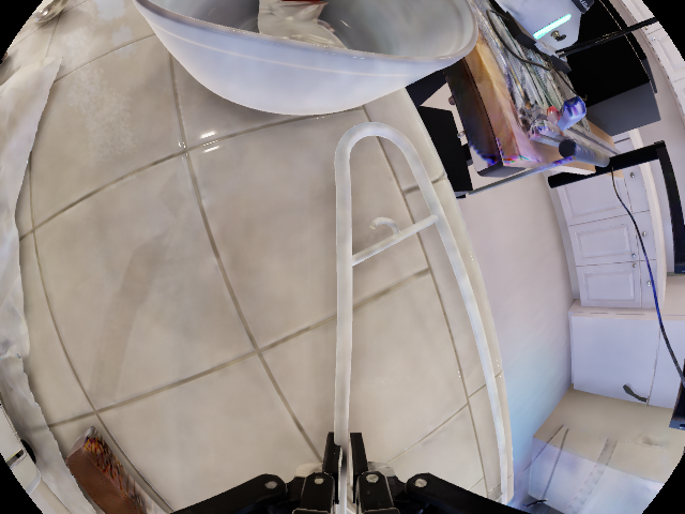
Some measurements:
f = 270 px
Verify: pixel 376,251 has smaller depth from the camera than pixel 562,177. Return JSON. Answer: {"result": true}
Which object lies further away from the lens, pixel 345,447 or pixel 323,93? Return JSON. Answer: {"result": "pixel 345,447"}
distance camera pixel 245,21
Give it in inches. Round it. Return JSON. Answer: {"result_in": 5}
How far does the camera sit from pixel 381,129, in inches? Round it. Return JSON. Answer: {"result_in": 5}
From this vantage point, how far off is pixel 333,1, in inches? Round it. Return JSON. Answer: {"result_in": 6}
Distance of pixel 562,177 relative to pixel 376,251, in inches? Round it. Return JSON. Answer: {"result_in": 26}
